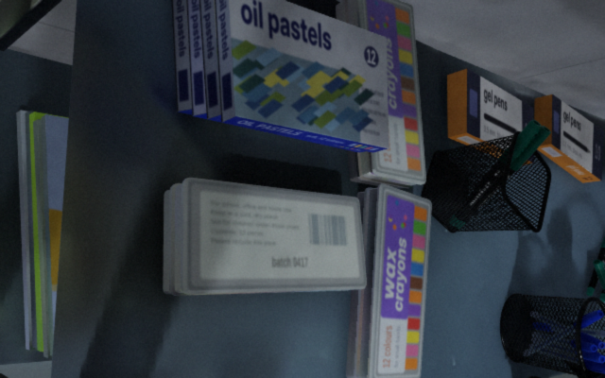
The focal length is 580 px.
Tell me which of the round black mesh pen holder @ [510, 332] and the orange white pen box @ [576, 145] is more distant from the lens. orange white pen box
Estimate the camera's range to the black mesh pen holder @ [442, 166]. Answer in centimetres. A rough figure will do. 61
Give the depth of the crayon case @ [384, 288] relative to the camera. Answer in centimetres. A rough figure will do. 50
